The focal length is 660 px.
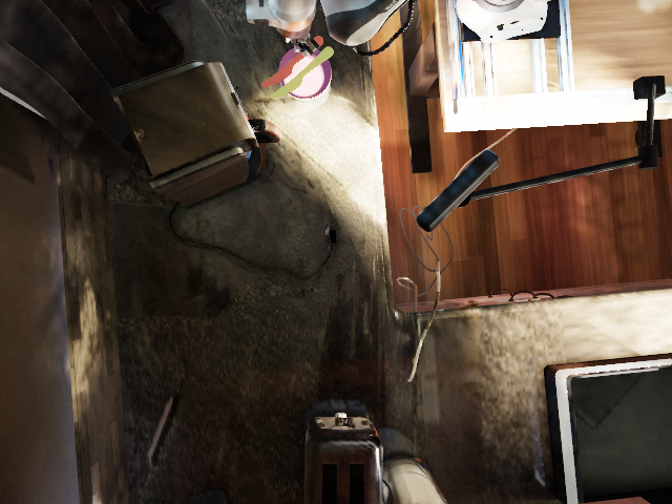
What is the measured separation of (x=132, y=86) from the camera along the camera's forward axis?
3.854 feet

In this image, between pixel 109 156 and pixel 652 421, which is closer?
pixel 109 156

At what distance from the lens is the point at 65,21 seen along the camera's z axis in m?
1.136

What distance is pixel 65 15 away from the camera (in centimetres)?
112.7

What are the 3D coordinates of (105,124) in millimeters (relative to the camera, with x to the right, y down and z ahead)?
(-476, -264, 1357)

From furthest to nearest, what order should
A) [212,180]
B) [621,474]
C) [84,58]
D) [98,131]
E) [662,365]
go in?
[621,474]
[662,365]
[212,180]
[98,131]
[84,58]

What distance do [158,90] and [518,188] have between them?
0.686m

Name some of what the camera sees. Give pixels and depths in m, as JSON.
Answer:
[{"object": "kitchen appliance", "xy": [202, 110], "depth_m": 1.176}, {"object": "green knife", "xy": [319, 58], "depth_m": 1.472}, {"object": "red knife", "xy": [282, 75], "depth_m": 1.471}]

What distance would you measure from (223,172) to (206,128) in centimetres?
13.4

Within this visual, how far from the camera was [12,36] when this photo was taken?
93.3 cm

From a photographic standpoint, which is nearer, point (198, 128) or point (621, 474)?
point (198, 128)

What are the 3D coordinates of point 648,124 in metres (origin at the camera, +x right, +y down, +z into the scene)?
(0.686, -0.280, 1.444)

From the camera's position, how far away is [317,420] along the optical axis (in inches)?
57.23

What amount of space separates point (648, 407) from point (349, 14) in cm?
114.3

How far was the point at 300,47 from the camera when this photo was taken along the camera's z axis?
1.391 meters

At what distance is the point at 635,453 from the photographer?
155.3cm

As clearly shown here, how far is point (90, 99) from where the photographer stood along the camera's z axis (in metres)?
1.246

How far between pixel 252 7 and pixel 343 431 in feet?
2.823
